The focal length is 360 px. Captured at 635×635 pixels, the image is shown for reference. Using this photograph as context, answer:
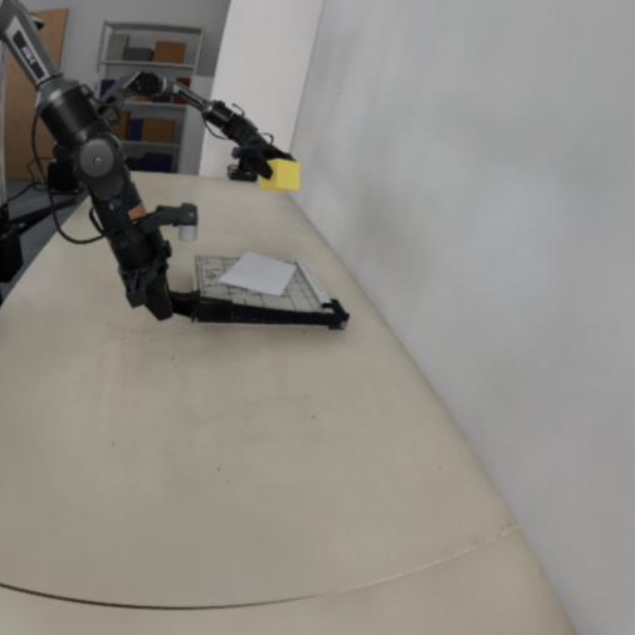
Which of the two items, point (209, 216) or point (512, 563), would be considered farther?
point (209, 216)

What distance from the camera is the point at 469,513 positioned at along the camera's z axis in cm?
35.0

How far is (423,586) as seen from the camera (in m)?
0.27

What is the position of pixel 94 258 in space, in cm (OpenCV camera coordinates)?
(-43.3, -11.4, 59.4)

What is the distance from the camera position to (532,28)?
0.30 meters

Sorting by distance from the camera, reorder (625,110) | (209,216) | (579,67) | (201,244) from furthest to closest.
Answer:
(209,216) → (201,244) → (579,67) → (625,110)

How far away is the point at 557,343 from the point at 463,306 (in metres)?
0.17

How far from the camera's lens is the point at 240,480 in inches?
12.89

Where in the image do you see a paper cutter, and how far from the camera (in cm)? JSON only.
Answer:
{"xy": [296, 297], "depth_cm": 59.0}

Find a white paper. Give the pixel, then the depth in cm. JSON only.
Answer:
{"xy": [245, 272], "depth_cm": 61.3}

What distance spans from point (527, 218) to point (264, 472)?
1.373 feet

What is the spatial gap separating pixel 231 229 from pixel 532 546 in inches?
34.83

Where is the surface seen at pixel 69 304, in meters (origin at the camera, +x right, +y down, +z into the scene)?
(-0.388, -0.018, 0.465)

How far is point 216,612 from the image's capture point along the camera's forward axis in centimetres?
21.1

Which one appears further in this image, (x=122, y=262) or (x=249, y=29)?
(x=249, y=29)

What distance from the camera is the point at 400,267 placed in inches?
24.83

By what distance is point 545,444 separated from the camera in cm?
33.4

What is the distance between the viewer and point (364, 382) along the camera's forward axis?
50.6cm

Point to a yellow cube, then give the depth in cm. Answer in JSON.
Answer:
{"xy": [286, 174], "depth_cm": 67.9}

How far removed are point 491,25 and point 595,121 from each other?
252 mm
